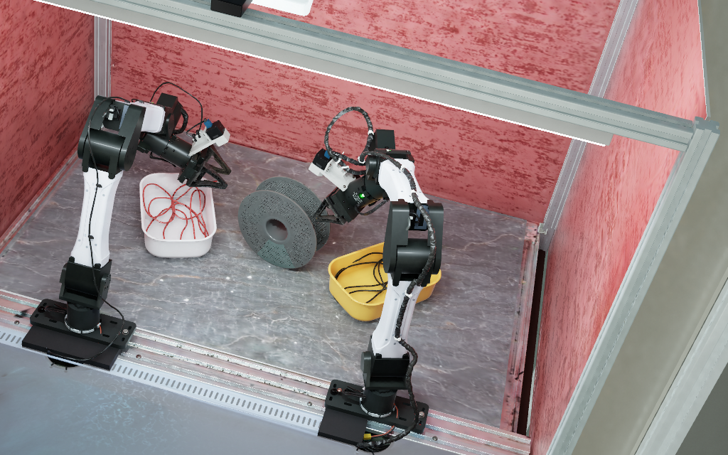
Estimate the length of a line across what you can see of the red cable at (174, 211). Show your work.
True span ~ 13.0 cm
Opposite edges: (145, 211), (202, 211)
Span in pixels = 202 - 145 = 57 px
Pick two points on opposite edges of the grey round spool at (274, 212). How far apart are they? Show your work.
True span ~ 18.7 cm
Opposite edges: (253, 191), (314, 252)
Span in pixels = sqrt((314 - 253)**2 + (252 - 191)**2) = 86 px
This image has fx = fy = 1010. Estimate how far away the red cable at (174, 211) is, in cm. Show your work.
Depth = focal length * true span / span in pixels = 1010 * 13.0 / 57 = 230.4 cm
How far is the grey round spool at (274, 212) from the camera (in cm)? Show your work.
Depth = focal length * true span / span in pixels = 1010 * 18.7 / 86 = 219.6 cm
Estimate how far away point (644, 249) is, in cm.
133.6
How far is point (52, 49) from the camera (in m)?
2.284
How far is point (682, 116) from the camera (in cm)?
139.0
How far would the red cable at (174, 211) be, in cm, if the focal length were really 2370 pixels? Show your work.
Depth = focal length * true span / span in pixels = 2370 * 13.0 / 57 = 540.5 cm
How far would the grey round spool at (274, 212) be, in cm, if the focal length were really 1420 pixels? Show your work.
Depth = focal length * true span / span in pixels = 1420 * 18.7 / 86 = 308.8 cm
